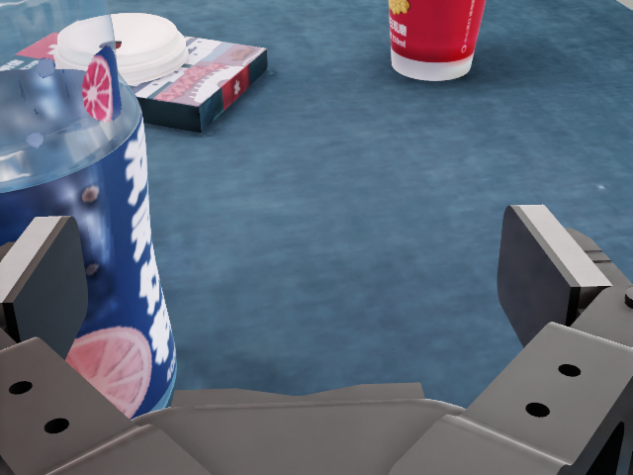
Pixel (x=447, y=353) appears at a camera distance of 0.288 meters.
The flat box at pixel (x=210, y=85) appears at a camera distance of 0.444 meters.
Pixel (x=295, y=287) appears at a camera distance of 0.321 meters.
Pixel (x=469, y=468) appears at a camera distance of 0.067 meters.
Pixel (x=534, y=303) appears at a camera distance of 0.133 meters.
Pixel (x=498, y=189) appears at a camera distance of 0.382 meters.
